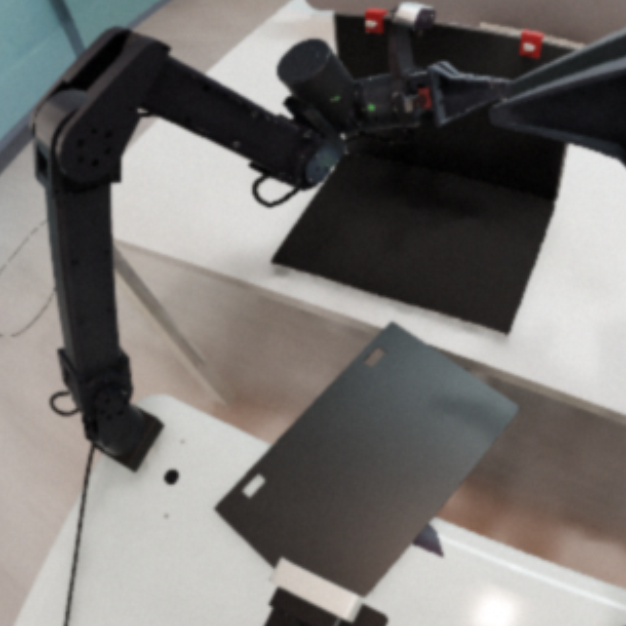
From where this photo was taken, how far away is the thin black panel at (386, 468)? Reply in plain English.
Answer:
I'd say 55.9 cm.
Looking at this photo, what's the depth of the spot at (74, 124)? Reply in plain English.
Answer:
35.5 cm, roughly.
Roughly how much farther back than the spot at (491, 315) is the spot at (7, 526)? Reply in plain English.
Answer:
Roughly 84.5 cm.
